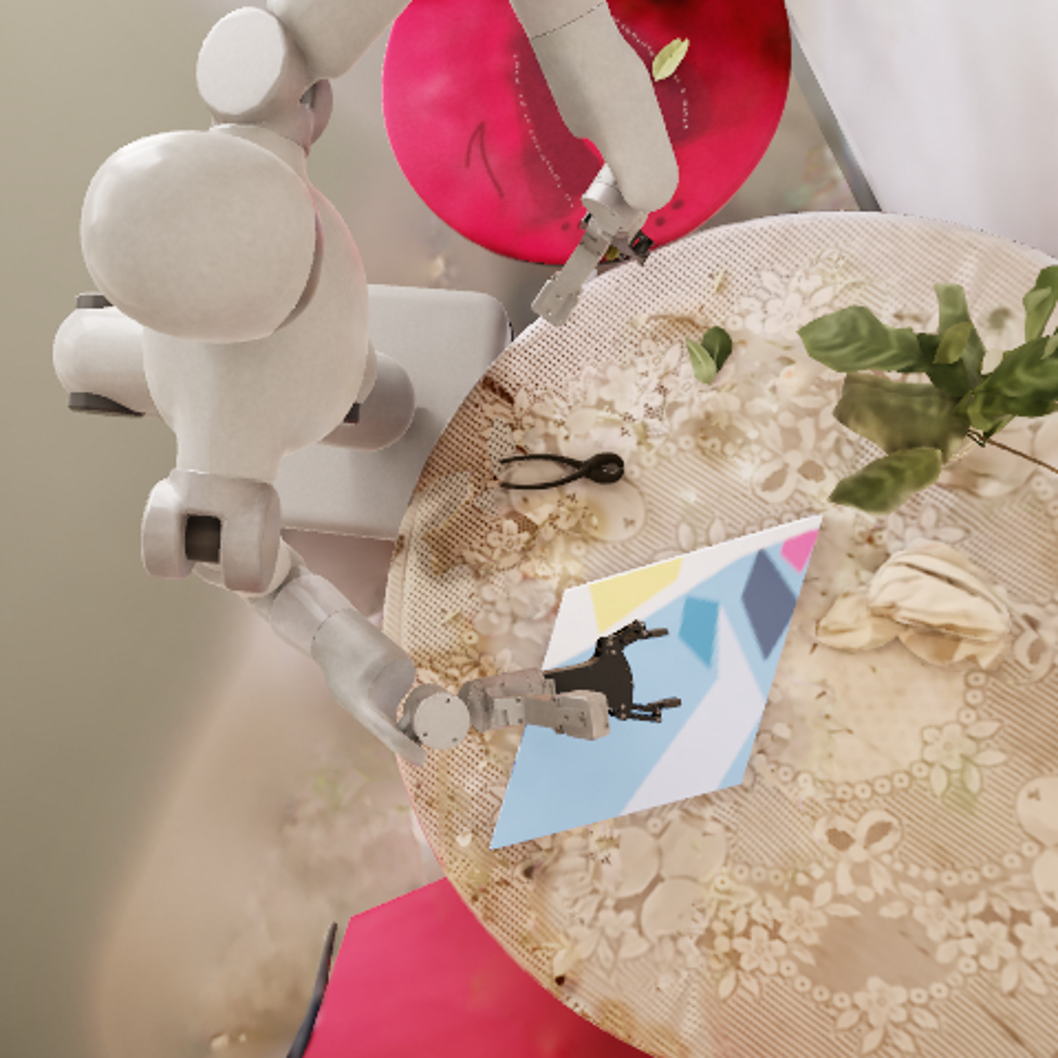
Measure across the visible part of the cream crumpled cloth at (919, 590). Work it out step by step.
Real size ≈ 12.1 cm
Edge pixels: (910, 648), (926, 553)
Size in pixels = sqrt((926 - 910)^2 + (648 - 553)^2) = 96 px
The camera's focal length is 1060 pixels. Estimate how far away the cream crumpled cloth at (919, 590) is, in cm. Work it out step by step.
Depth = focal length * real size / size in pixels = 1060 * 12.1 / 96 = 133.6 cm
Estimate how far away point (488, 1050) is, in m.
1.685
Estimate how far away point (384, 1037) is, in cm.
179.3
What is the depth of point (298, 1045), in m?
1.857
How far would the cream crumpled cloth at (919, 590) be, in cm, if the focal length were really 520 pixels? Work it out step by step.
Depth = focal length * real size / size in pixels = 520 * 12.1 / 96 = 65.5 cm
